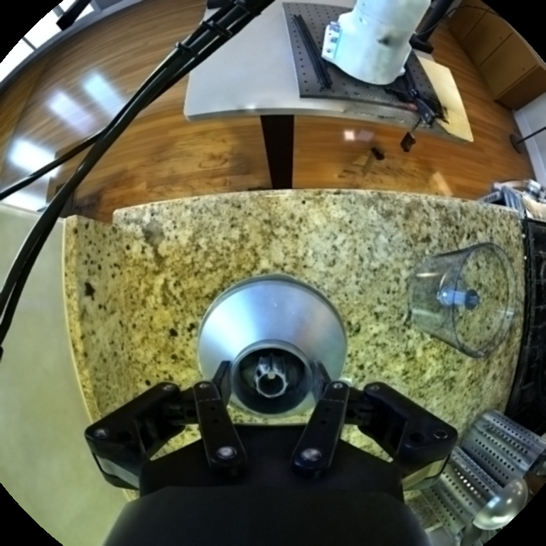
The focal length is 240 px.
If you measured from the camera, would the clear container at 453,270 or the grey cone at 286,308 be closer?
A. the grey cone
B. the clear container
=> A.
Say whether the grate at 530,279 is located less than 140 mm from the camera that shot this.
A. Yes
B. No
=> B.
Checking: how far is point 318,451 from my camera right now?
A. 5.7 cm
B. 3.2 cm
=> A.
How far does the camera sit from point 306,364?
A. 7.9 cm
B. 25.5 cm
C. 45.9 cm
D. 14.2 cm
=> D.
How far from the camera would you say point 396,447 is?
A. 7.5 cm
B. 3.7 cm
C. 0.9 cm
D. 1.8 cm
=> A.
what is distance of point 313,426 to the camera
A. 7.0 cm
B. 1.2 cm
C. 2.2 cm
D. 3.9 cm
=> A.
